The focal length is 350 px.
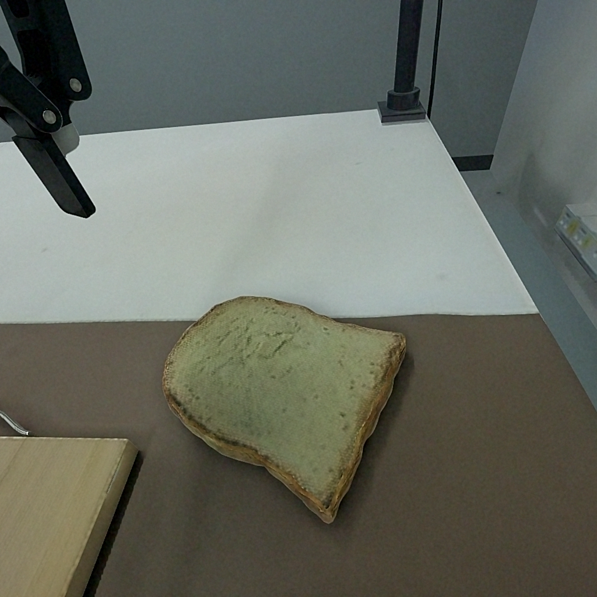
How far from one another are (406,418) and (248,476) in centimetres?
9.7

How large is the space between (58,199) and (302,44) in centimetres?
179.5

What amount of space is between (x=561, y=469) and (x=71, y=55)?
11.69 inches

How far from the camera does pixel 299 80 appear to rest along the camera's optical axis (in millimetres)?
1682

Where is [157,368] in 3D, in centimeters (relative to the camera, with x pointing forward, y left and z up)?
(25.4, 10.3, -5.1)

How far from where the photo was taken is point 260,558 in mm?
167

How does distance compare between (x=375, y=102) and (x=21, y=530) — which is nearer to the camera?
(x=21, y=530)

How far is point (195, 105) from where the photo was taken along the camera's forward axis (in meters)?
1.802

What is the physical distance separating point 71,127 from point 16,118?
1.9cm

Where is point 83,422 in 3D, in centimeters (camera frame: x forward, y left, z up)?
(22.8, 14.1, -8.1)

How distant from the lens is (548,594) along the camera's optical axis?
0.480ft

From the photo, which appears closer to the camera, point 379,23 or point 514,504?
point 514,504

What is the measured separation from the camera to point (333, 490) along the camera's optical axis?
16.6cm

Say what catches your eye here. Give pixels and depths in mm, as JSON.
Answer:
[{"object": "bread slice", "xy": [253, 368], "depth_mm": 221}]

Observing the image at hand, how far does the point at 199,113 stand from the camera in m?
1.826

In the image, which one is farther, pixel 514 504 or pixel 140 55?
pixel 140 55

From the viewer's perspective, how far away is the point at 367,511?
0.576 feet

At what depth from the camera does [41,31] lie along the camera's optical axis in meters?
0.136
